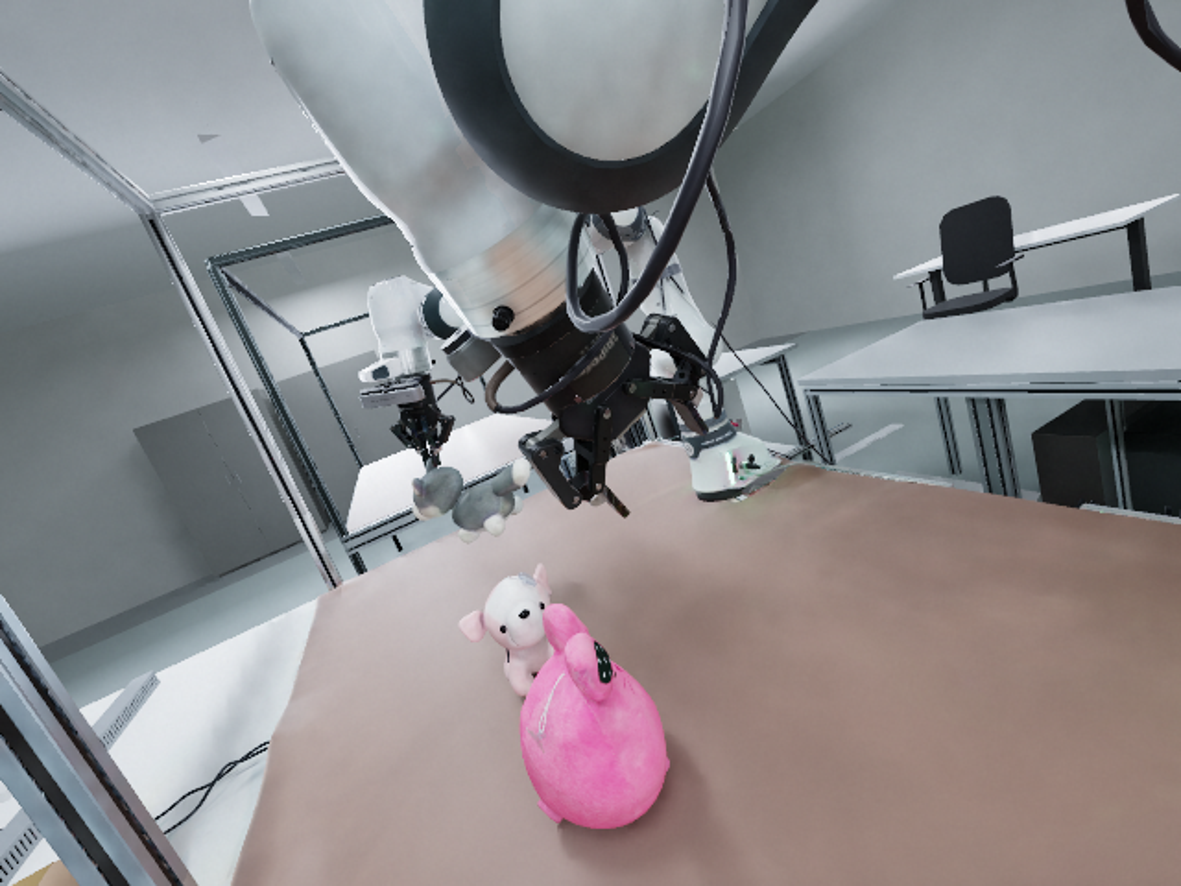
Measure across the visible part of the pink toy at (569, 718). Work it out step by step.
Physical size ≈ 14.6 cm
Edges: (520, 728), (653, 702)
Size in the image = sqrt((653 - 520)^2 + (728 - 702)^2) = 136 px
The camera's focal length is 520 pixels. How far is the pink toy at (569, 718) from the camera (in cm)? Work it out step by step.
Distance from the camera = focal length * physical size / size in the image = 520 * 14.6 / 136 = 55.8 cm
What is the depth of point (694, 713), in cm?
64.7
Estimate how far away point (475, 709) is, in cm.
80.3
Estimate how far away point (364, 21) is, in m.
0.20
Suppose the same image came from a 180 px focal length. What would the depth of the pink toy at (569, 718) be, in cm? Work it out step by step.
Distance from the camera = focal length * physical size / size in the image = 180 * 14.6 / 136 = 19.3 cm
